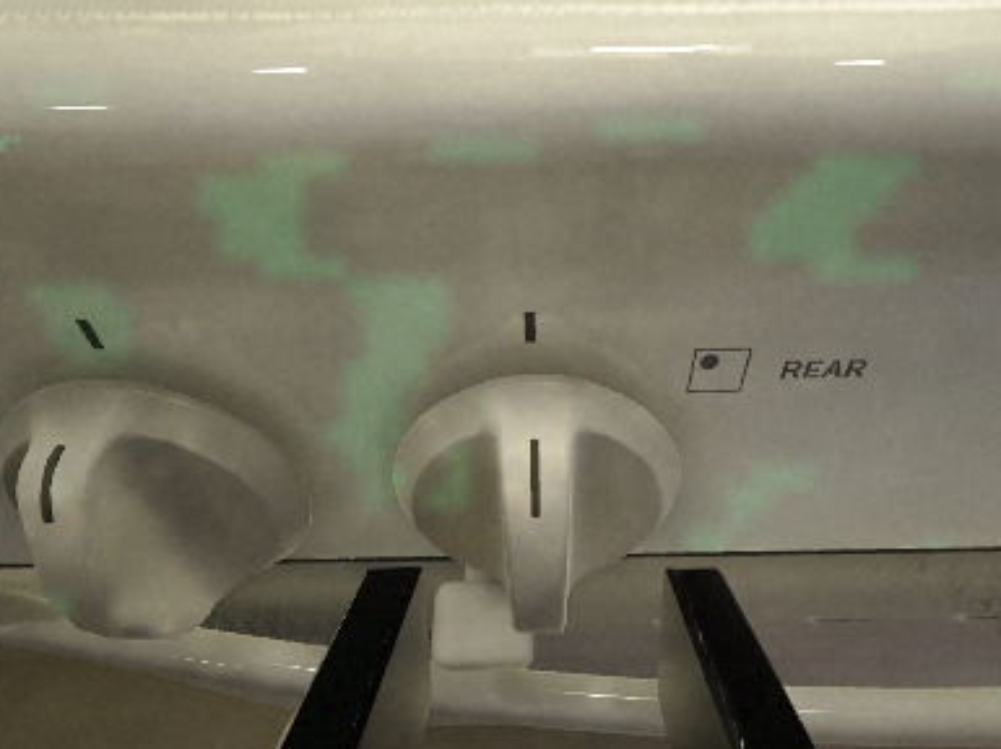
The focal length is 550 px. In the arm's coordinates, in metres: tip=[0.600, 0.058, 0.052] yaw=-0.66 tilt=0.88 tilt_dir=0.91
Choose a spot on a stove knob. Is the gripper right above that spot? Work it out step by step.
Stove knob: at (542, 503)
Going straight down, the gripper lands at: (544, 688)
Gap right in the image ≈ -0.001 m
Gap up in the image ≈ 0.017 m
Image right, in the arm's axes = (cos(yaw), sin(yaw)) = (cos(-0.66), sin(-0.66)) = (0.790, -0.613)
Image up, in the arm's axes = (-sin(yaw), cos(yaw)) = (0.613, 0.790)
Move = gap right · image right + gap up · image up = -0.001 · (0.790, -0.613) + 0.017 · (0.613, 0.790) = (0.010, 0.014) m
Target = tip + move = (0.600, 0.058) + (0.010, 0.014) = (0.610, 0.072) m
Length of the move = √(0.010² + 0.014²) = 0.017 m
Lined up (within 0.02 m)? 0.017 < 0.02, so yes
